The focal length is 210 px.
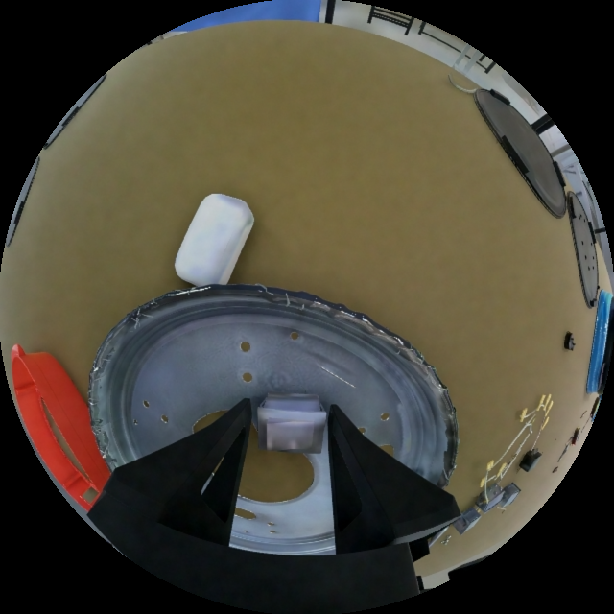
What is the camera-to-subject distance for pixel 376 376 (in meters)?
0.108

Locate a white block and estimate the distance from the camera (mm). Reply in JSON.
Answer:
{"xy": [228, 217], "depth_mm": 83}

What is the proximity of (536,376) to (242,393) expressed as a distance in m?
0.269

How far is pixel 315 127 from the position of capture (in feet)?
0.340

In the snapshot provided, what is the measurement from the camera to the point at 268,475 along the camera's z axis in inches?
4.35

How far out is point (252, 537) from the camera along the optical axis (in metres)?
0.110

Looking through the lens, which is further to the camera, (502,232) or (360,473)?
(502,232)

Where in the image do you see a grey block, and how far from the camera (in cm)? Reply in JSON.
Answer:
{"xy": [290, 426], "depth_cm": 8.2}

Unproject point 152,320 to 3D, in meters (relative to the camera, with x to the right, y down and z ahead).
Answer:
(-0.077, 0.007, 0.087)

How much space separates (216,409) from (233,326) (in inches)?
2.04

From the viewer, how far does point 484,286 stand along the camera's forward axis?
11.0 centimetres

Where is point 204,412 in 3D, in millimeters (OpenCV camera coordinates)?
(-61, 63, 107)

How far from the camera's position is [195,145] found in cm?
10.2

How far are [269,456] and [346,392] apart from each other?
0.066 meters

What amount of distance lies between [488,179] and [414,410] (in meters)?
0.189

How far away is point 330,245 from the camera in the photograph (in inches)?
4.20

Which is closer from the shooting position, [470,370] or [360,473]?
[360,473]

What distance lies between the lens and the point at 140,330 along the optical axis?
88 millimetres
